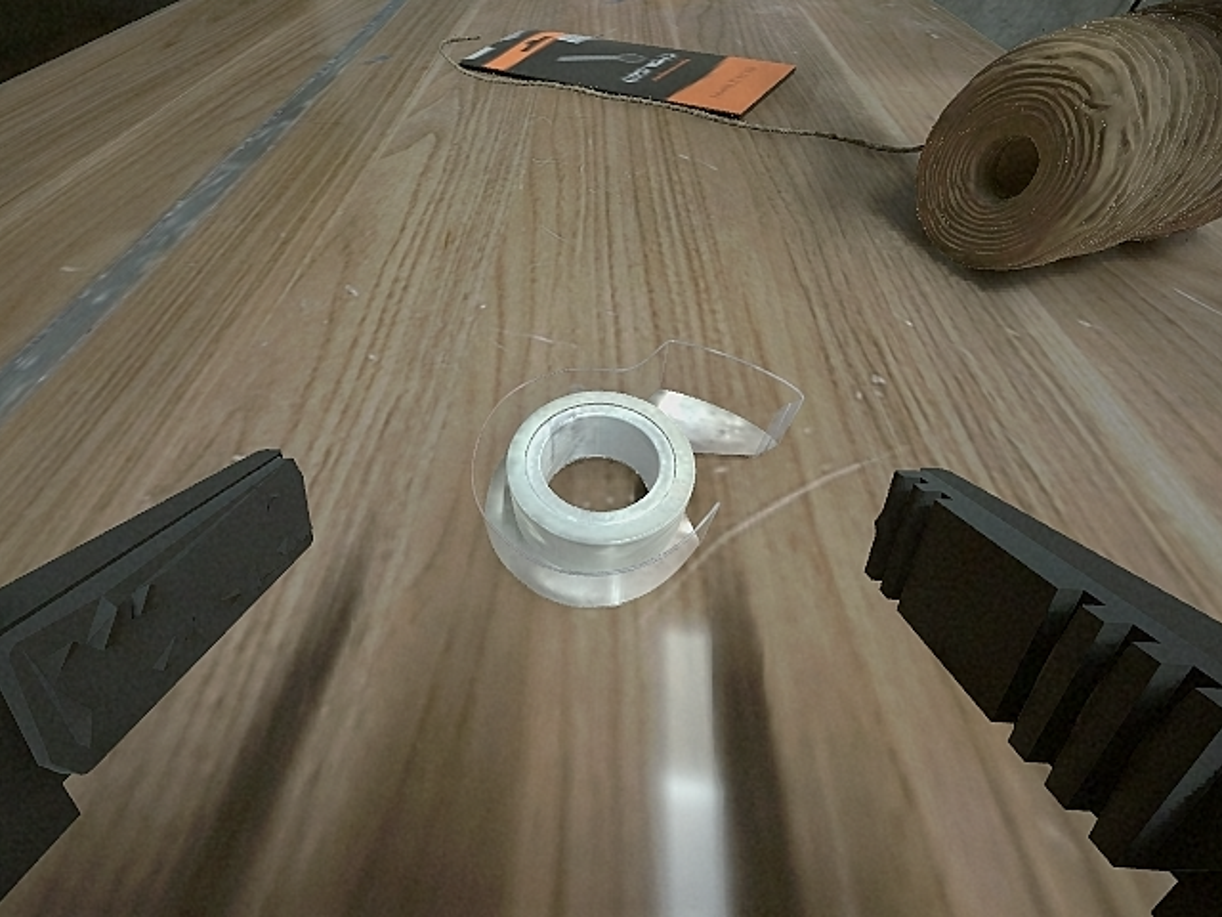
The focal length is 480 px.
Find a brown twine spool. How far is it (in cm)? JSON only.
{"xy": [993, 191], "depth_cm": 16.9}
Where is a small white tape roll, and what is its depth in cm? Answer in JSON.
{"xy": [627, 423], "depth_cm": 12.1}
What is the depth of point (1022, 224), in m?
0.158
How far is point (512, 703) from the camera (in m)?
0.101
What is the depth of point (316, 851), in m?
0.088
